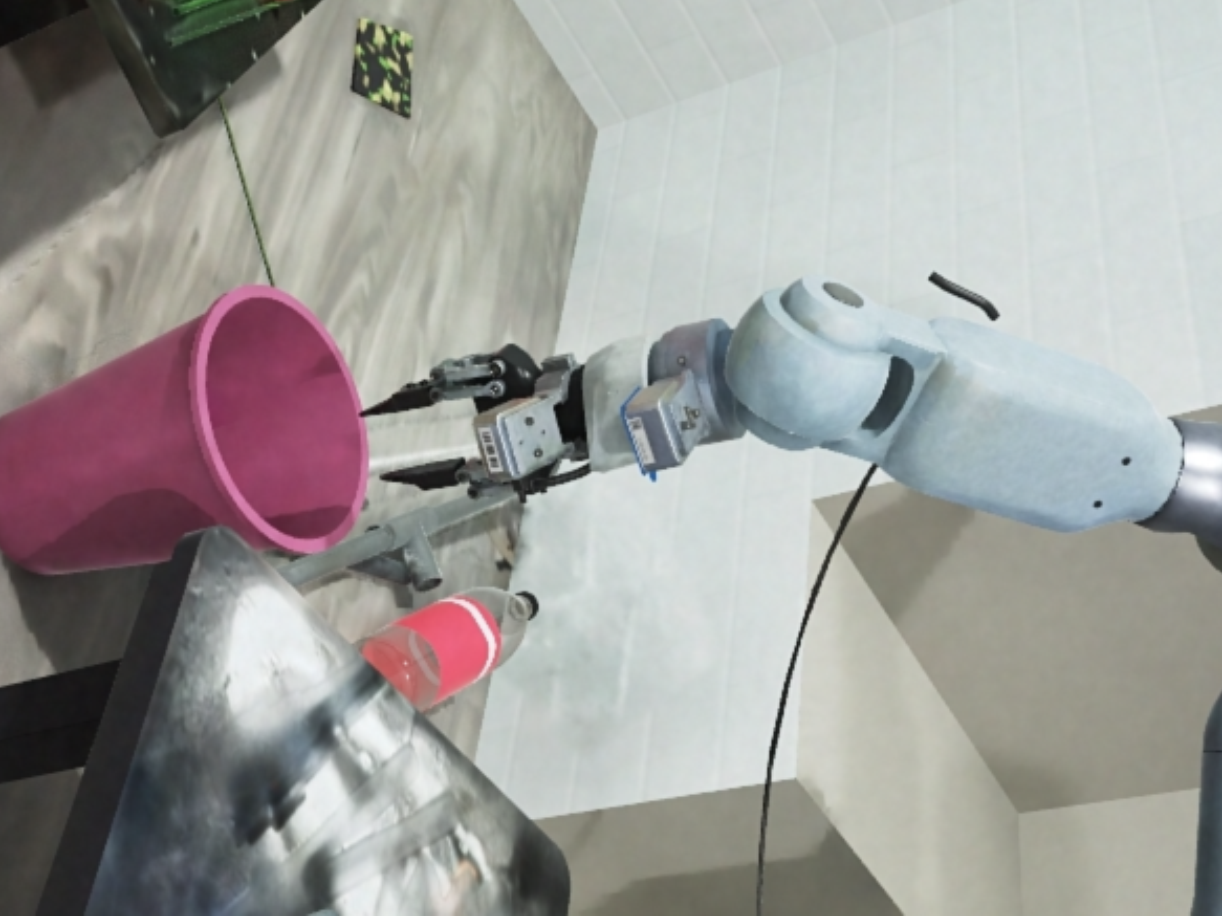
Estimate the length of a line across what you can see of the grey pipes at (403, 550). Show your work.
True size ≈ 7.4 cm
Opposite edges: (391, 518), (418, 590)
Apparent size = √((418 - 391)² + (590 - 518)²) = 77 px
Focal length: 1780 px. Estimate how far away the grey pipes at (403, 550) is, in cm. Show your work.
Depth = focal length × true size / apparent size = 1780 × 7.4 / 77 = 171.1 cm
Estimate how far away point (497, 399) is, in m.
1.127
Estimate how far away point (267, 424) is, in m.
1.336
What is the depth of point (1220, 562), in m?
1.179
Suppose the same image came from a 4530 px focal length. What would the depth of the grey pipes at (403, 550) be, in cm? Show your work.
Depth = focal length × true size / apparent size = 4530 × 7.4 / 77 = 435.4 cm
